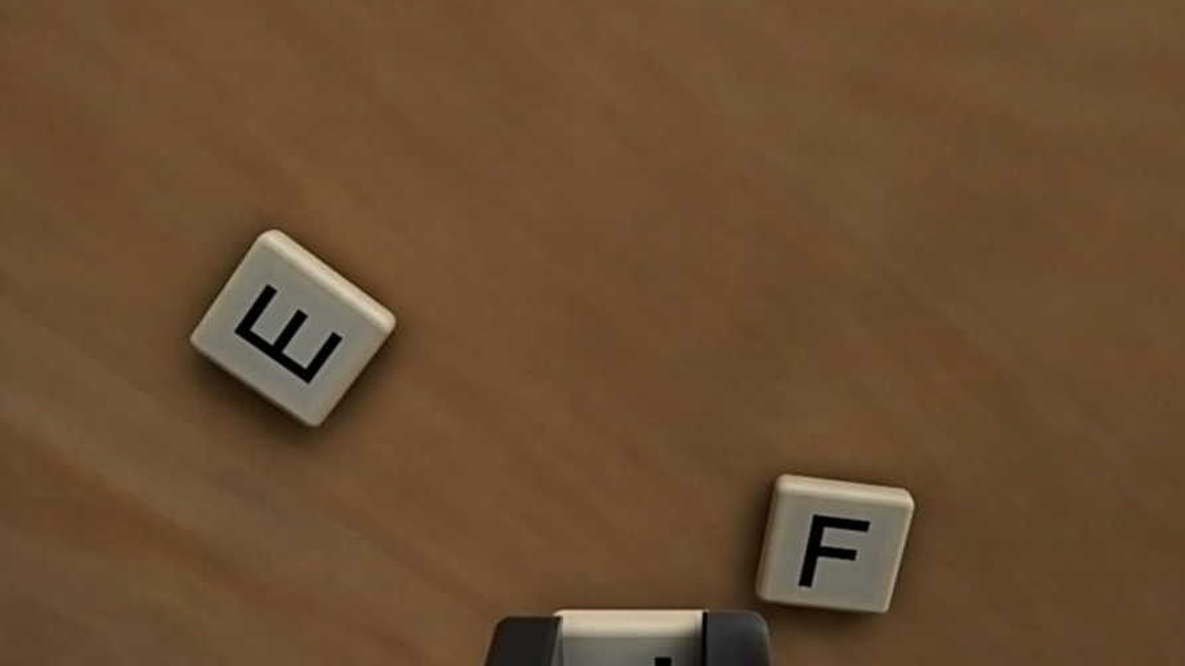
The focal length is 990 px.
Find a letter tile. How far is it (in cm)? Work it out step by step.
Position in the image: (804, 566)
Edge pixels: (765, 537), (901, 554)
Apparent span = √((901 − 765)² + (554 − 537)²) = 137 px
True span ≈ 1.9 cm
Distance from the camera = focal length × true span ÷ apparent span = 990 × 1.9 ÷ 137 = 13.7 cm
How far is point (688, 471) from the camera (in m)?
0.134
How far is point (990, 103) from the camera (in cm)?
11.7
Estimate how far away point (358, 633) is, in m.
0.144
